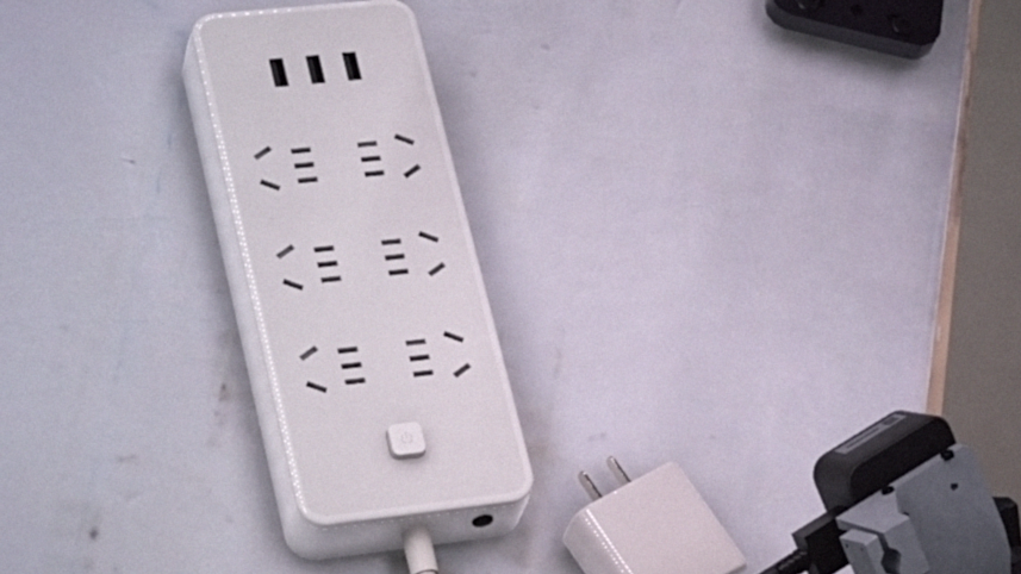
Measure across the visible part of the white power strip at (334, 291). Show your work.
Actual size ~ 9.0 cm
Edges: (235, 314), (477, 260)
Apparent size = sqrt((477 - 235)**2 + (314 - 260)**2) = 248 px
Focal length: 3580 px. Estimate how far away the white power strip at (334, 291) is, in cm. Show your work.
Depth = focal length * actual size / apparent size = 3580 * 9.0 / 248 = 129.9 cm
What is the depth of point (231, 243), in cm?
130.0
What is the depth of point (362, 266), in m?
1.297
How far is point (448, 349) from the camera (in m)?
1.289
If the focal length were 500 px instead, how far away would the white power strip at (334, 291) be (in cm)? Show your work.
Depth = focal length * actual size / apparent size = 500 * 9.0 / 248 = 18.1 cm
